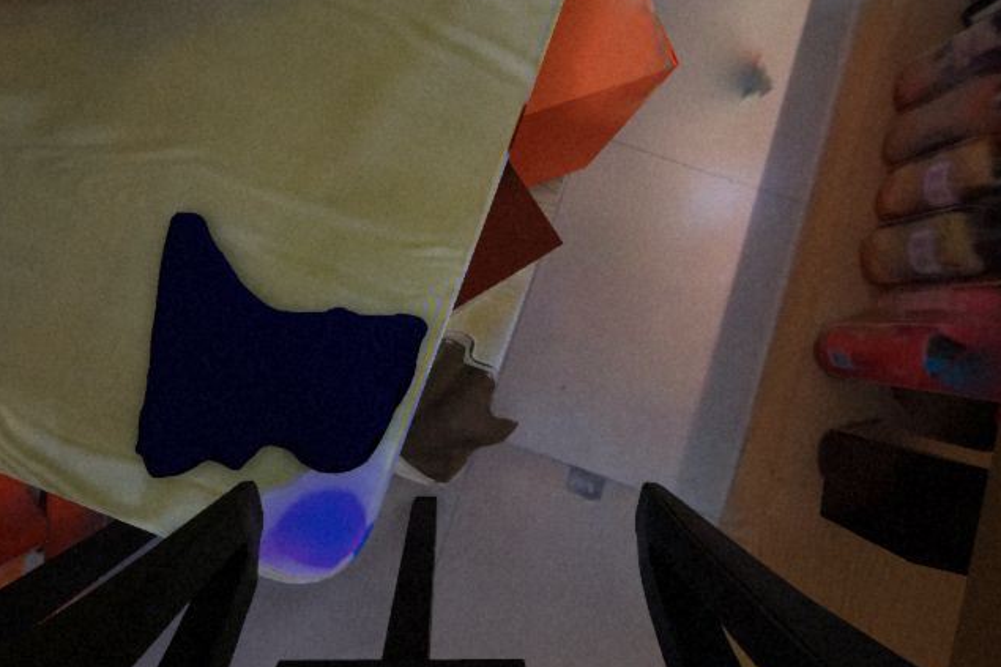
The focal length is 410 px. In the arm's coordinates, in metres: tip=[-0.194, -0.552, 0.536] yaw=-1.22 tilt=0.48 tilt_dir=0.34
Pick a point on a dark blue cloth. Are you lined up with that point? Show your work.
Dark blue cloth: at (210, 325)
Where the gripper would land: (447, 350)
Gap right in the image: about -0.157 m
Gap up in the image: about 0.042 m
Image right, in the arm's axes = (cos(yaw), sin(yaw)) = (cos(-1.22), sin(-1.22)) = (0.344, -0.939)
Image up, in the arm's axes = (-sin(yaw), cos(yaw)) = (0.939, 0.344)
Move = gap right * image right + gap up * image up = -0.157 * (0.344, -0.939) + 0.042 * (0.939, 0.344) = (-0.015, 0.162) m
Target = tip + move = (-0.194, -0.552) + (-0.015, 0.162) = (-0.209, -0.390) m
Distance to move = sqrt((-0.015)^2 + 0.162^2) = 0.163 m
Lined up (within 0.02 m)? 0.163 >= 0.02, so no
